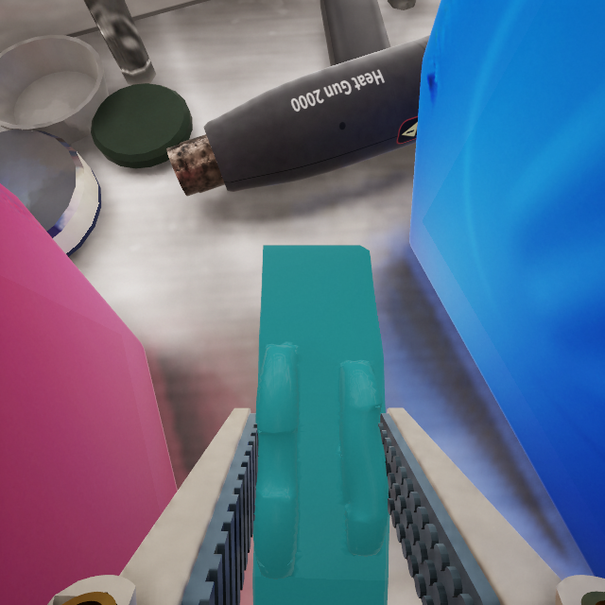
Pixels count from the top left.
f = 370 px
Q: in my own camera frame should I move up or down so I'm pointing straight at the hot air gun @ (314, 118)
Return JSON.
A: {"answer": "up"}
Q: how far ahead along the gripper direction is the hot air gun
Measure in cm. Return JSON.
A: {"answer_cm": 16.5}
